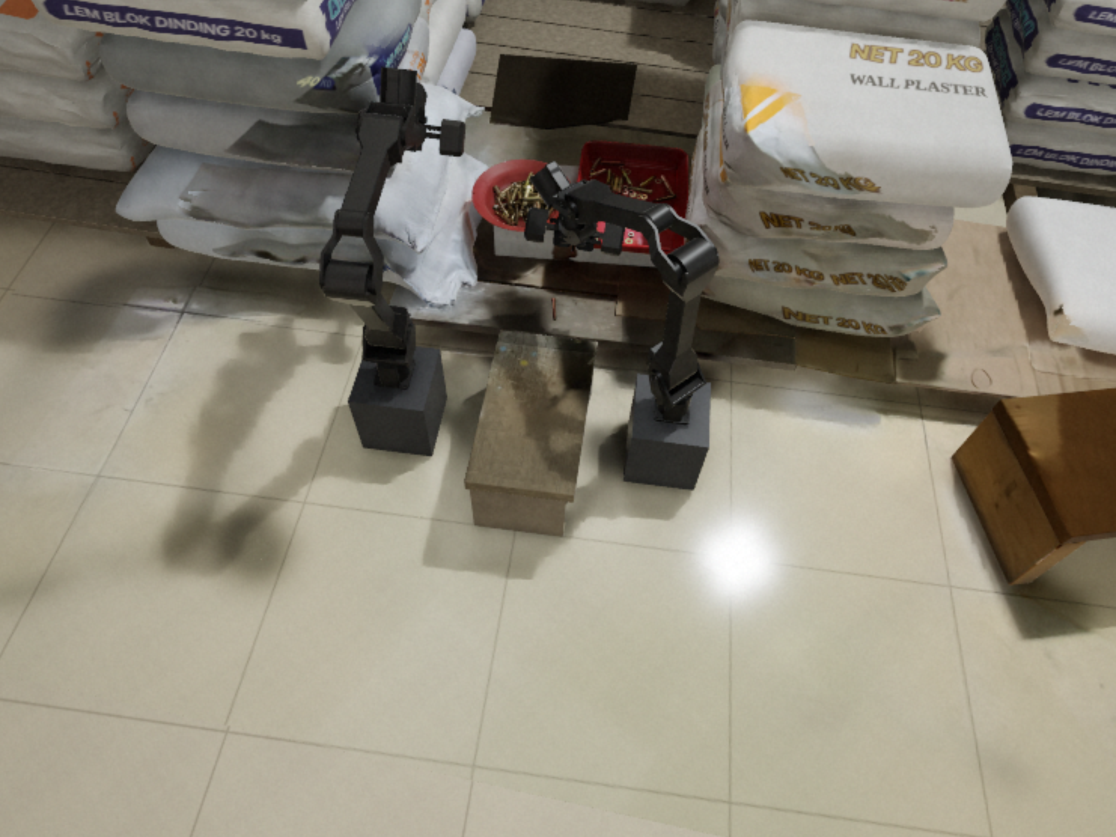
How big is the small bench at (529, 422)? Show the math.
Real span ≈ 36.8 cm
Opposite edges: (512, 529), (544, 335)
Span in the image = √((544 − 512)² + (529 − 335)²) = 197 px
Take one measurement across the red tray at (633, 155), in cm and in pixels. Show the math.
Real span ≈ 25.6 cm
Opposite edges: (581, 149), (687, 185)
Span in the image = √((687 − 581)² + (185 − 149)²) = 112 px
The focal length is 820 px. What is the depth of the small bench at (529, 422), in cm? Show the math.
Depth = focal length × real span ÷ span in the image = 820 × 36.8 ÷ 197 = 153.2 cm
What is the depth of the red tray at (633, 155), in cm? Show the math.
Depth = focal length × real span ÷ span in the image = 820 × 25.6 ÷ 112 = 187.4 cm
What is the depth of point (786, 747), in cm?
135.1
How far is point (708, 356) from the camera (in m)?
1.73
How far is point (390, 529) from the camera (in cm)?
154.3
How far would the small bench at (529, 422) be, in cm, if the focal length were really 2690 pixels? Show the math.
Depth = focal length × real span ÷ span in the image = 2690 × 36.8 ÷ 197 = 502.5 cm
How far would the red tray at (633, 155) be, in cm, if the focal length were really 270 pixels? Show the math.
Depth = focal length × real span ÷ span in the image = 270 × 25.6 ÷ 112 = 61.7 cm
